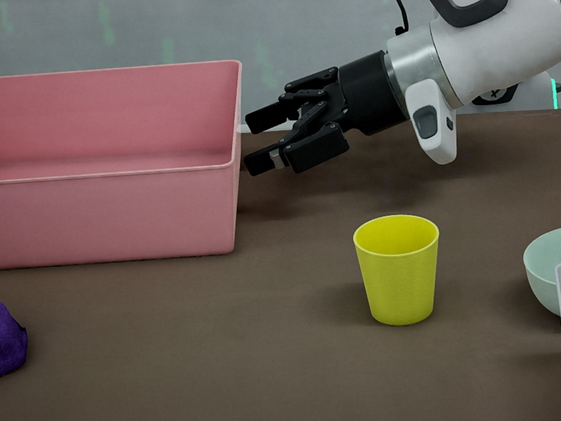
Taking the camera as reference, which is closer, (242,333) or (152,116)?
(242,333)

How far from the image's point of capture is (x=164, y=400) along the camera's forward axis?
2421 mm

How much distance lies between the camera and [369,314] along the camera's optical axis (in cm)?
252.3

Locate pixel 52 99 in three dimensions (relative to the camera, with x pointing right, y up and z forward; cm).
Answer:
(-23.5, 11.4, 282.3)

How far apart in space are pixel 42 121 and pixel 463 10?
48.3cm

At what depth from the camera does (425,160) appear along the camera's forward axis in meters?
2.790

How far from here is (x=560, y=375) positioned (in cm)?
239.9

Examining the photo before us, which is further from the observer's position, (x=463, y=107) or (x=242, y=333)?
(x=463, y=107)

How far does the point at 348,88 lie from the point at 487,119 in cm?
24.8

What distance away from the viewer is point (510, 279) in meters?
2.558

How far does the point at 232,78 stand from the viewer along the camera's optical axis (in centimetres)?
280.8

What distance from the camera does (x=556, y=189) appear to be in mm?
2707

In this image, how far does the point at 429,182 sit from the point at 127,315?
367 mm

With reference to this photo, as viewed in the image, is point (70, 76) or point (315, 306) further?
point (70, 76)

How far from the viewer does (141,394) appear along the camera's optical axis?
2.434m

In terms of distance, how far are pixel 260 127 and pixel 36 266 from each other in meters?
0.276

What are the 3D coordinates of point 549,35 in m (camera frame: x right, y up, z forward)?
(0.257, 0.167, 2.619)
